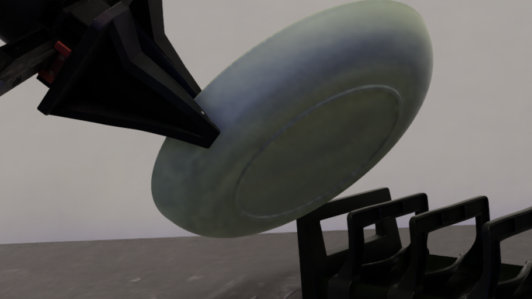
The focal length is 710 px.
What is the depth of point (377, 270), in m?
0.587
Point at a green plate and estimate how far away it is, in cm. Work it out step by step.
Pixel: (256, 177)
Endpoints: (166, 218), (425, 23)
Apparent size = sqrt((425 - 166)^2 + (218 - 23)^2) = 324 px
True size ≈ 18.3 cm
Depth = focal length * true size / apparent size = 710 * 18.3 / 324 = 40.1 cm
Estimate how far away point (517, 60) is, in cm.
79.6
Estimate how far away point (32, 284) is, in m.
0.746
